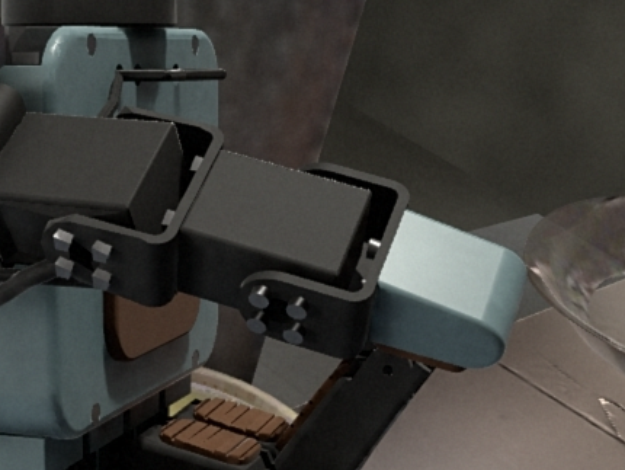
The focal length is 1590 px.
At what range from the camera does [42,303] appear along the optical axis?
333 millimetres

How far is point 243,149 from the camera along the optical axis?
0.658m

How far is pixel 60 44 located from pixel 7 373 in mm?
71

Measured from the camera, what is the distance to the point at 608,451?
2.418ft

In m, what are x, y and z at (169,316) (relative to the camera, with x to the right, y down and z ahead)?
(-0.035, 0.020, 0.389)

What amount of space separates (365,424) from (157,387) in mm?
54

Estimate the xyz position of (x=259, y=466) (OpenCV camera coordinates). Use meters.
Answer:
(-0.013, 0.058, 0.396)

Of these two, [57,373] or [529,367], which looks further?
[529,367]

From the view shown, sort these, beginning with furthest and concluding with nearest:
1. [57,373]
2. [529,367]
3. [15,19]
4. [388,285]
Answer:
[529,367], [15,19], [57,373], [388,285]

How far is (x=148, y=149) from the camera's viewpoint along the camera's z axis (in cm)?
29.7

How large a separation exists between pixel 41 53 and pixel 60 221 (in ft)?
0.187

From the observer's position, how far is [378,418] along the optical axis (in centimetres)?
37.5

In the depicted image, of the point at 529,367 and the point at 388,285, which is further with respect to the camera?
the point at 529,367

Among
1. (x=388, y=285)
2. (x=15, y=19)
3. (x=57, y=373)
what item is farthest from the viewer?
(x=15, y=19)

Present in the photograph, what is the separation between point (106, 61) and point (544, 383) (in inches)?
18.38

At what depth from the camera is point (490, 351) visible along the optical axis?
28.6 cm

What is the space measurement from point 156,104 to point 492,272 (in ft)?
0.405

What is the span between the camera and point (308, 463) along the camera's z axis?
0.381 m

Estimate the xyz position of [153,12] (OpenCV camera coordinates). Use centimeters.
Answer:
(-3.7, -5.1, 36.8)

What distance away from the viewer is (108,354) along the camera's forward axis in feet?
1.184

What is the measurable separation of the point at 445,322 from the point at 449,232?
19 millimetres

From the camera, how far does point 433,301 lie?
11.14 inches
